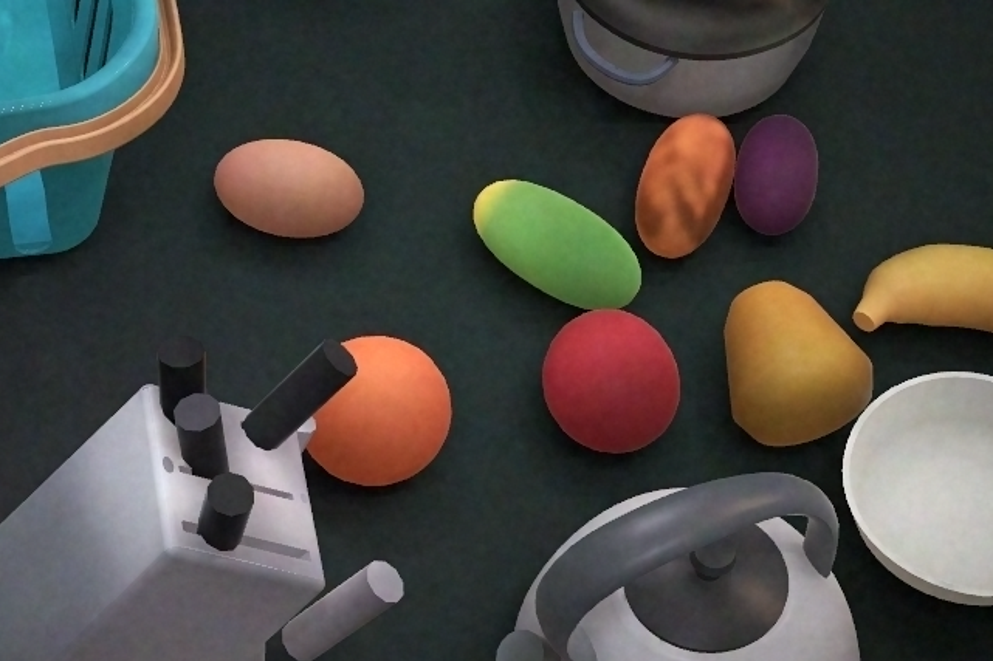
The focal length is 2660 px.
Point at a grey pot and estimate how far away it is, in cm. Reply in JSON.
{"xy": [719, 82], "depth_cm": 110.2}
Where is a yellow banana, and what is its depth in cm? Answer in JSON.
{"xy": [939, 282], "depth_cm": 105.6}
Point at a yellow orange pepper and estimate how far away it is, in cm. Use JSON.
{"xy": [815, 393], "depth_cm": 100.2}
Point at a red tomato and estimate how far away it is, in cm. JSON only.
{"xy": [632, 384], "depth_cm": 100.2}
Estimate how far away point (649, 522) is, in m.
0.878
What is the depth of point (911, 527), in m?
1.019
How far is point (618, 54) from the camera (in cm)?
110.3
